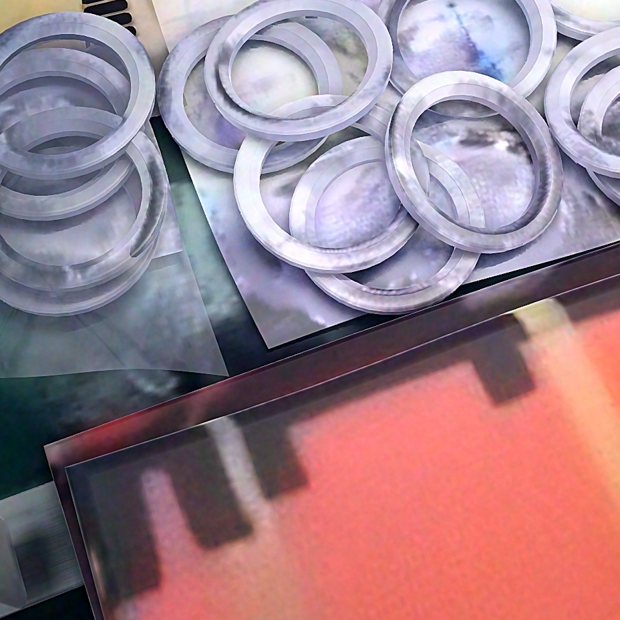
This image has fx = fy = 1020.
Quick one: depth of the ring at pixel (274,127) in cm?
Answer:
43.8 cm
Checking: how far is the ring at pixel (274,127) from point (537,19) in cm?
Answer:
14.1 cm
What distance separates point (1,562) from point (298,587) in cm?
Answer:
11.0 cm
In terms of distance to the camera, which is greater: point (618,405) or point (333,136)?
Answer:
Point (333,136)
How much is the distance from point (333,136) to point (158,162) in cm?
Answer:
8.4 cm
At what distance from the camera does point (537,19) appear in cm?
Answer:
47.8 cm
